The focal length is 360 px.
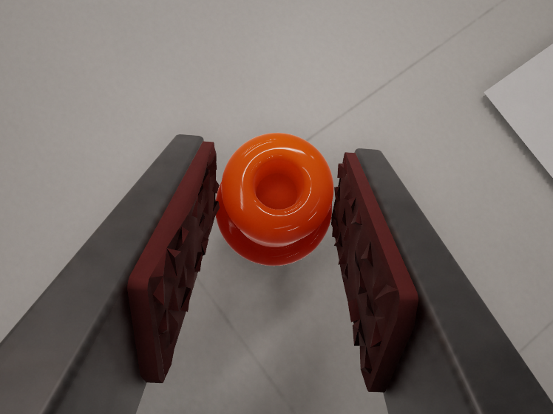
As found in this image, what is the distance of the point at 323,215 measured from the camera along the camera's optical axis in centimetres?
5.5

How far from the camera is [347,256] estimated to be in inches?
2.41

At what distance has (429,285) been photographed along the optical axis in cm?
3.7

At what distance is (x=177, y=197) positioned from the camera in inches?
1.97

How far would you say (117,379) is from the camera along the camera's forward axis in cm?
3.5

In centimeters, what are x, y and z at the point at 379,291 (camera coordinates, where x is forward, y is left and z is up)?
(4.2, -1.2, -1.0)

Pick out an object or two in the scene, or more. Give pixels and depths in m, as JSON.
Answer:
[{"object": "orange stepped cylinder", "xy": [265, 226], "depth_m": 0.053}]

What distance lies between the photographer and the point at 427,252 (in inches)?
1.66

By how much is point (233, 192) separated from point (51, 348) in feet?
0.101

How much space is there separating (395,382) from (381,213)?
2.1 centimetres

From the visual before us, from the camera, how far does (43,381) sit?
0.026 m

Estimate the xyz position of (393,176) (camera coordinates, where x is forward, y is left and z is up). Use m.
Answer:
(0.060, -0.020, 0.005)

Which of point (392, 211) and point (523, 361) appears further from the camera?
point (392, 211)

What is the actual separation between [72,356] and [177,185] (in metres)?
0.029

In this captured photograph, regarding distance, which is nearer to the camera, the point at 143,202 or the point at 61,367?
the point at 61,367

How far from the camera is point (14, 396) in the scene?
2.5 centimetres
